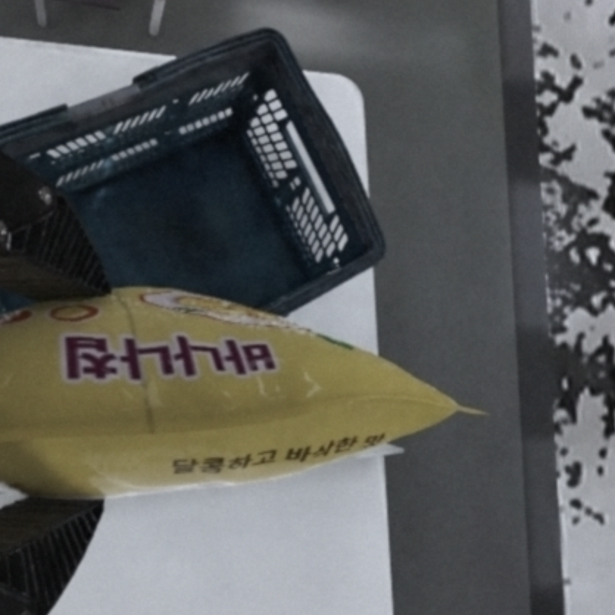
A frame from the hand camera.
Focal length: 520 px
Query: how far forward must the claw go to be level with the dark blue crate located at <236, 230>
Report lengths in centimetres.
Result: Roughly 33.6 cm.
Query: in the cam frame, jaws up or down toward the dark blue crate located at <236, 230>
Result: Up.
